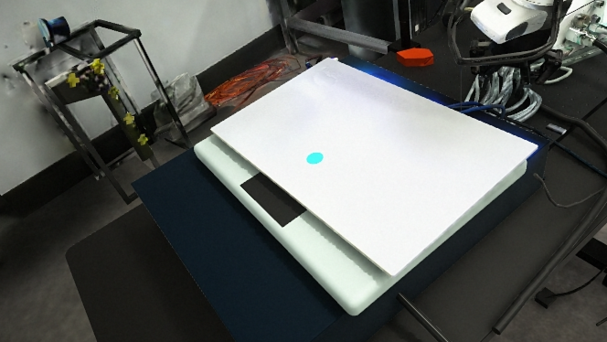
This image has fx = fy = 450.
Operator: How far from the camera would you say the silver laptop at x=396, y=160 is?
Robot: approx. 0.57 m
Operator: What's the 3D distance the silver laptop at x=396, y=160 to pixel x=422, y=189?
Robot: approx. 0.06 m
Operator: Camera distance of pixel x=432, y=10?
Robot: approx. 2.14 m
